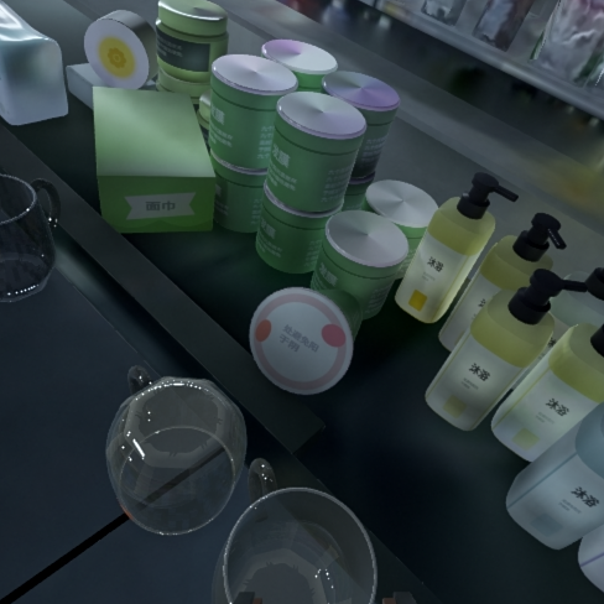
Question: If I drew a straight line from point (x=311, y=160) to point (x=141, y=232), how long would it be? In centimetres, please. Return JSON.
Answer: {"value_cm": 24.1}

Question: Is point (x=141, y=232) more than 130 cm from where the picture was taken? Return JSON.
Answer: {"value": false}

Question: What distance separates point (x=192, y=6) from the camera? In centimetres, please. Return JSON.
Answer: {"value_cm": 68.6}

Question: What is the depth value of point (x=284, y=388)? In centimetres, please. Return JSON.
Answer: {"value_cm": 44.0}

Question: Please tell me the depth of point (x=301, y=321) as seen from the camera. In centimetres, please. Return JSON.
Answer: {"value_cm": 42.1}

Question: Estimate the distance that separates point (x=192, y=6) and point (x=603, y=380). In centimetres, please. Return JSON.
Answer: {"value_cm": 68.9}

